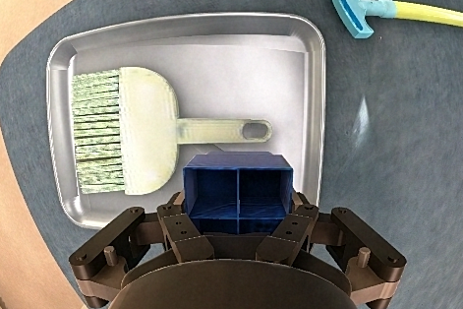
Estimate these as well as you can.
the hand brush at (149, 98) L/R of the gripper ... left
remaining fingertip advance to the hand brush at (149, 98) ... 4cm
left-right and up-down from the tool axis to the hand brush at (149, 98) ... 8cm left, 7cm up
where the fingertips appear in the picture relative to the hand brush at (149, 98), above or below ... below
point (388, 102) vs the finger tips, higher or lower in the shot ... higher
